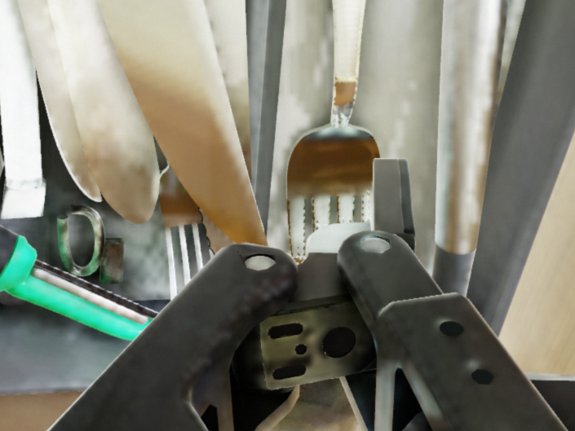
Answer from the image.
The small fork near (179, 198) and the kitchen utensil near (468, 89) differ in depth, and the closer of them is the kitchen utensil.
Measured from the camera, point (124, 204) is 304 millimetres away.
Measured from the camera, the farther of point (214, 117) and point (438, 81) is point (438, 81).
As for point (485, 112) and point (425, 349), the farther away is point (485, 112).
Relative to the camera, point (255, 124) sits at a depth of 291 millimetres.
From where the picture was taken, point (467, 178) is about 273 millimetres away.
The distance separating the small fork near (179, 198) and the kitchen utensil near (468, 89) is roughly 123 millimetres.
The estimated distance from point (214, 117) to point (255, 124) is 34 millimetres.
